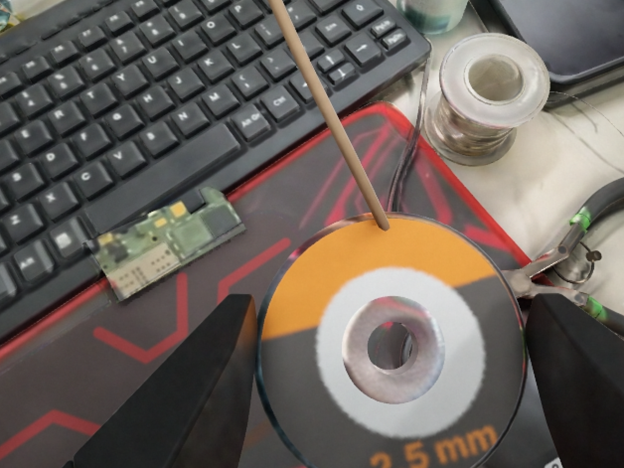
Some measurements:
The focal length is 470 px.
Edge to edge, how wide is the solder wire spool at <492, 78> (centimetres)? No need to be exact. 4 centimeters
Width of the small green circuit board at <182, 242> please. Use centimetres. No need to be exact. 3 centimeters
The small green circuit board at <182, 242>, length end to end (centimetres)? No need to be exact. 6 centimeters
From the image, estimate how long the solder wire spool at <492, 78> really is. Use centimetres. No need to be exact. 6 centimeters
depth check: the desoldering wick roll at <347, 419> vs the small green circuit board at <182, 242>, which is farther the small green circuit board
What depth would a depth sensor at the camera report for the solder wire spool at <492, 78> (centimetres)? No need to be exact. 23 centimeters
